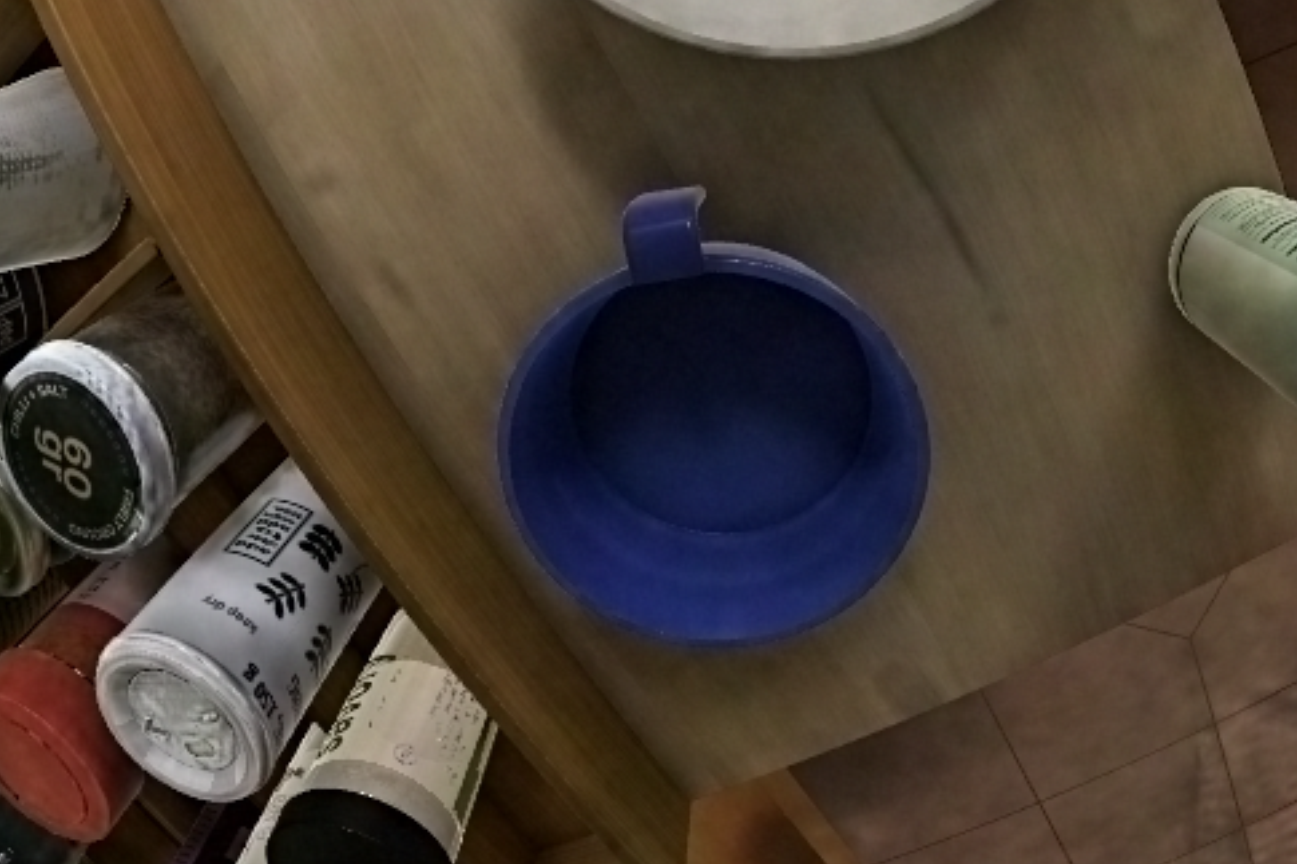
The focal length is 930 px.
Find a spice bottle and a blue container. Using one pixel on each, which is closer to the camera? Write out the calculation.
Spice bottle: at (426, 715), depth ≈ 23.9 cm
Blue container: at (787, 472), depth ≈ 27.9 cm
Comparison: 23.9 < 27.9
Closer to the camera: spice bottle
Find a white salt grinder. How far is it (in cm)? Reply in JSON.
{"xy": [14, 196], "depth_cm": 18.2}
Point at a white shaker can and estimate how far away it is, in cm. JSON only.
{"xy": [274, 624], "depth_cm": 19.4}
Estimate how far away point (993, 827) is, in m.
1.64
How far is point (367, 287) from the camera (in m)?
0.26
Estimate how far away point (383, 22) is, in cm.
22.3
